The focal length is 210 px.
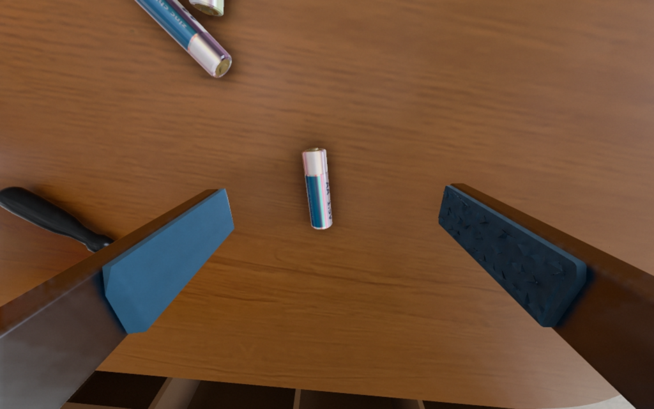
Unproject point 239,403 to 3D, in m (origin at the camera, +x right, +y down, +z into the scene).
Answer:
(-0.501, 1.135, 1.200)

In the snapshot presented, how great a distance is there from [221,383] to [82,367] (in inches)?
67.83

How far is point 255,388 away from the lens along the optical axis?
1273mm

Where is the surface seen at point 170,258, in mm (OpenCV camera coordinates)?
(-45, 16, 60)

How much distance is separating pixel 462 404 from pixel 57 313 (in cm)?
203.3

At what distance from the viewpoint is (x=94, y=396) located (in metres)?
1.144

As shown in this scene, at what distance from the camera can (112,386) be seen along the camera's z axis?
119.3 cm

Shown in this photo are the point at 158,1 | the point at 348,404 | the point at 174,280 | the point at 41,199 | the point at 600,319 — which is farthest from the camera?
the point at 348,404

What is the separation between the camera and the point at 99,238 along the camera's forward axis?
0.485 feet

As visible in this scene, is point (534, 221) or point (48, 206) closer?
point (534, 221)

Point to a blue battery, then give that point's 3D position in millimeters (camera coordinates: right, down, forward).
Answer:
(311, 166), at (-9, -22, 119)

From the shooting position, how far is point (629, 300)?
36mm

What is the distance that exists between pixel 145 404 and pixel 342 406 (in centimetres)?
109.3

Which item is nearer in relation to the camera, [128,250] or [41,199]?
[128,250]

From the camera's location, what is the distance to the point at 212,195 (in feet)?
0.277

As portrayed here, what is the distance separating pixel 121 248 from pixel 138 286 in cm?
1.0

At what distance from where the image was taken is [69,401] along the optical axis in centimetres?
111.3

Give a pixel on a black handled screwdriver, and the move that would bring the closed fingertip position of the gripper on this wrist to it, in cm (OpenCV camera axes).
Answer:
(59, 216), offset (-18.1, 0.7, 4.5)

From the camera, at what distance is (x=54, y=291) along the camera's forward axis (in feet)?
0.127
